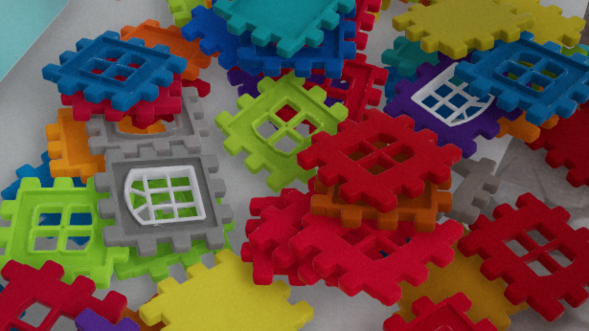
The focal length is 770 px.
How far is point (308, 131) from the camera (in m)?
0.372
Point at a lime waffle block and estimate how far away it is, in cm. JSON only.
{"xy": [257, 147], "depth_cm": 36.1}
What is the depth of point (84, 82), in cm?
35.6
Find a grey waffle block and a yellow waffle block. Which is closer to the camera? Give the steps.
Grey waffle block: at (141, 234), depth ≈ 31.6 cm
Yellow waffle block: at (444, 15), depth ≈ 38.3 cm
Comparison: 31.6 < 38.3
Closer to the camera: grey waffle block
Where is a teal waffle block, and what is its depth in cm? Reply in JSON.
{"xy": [269, 13], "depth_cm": 37.3}
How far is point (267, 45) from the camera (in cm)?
36.9
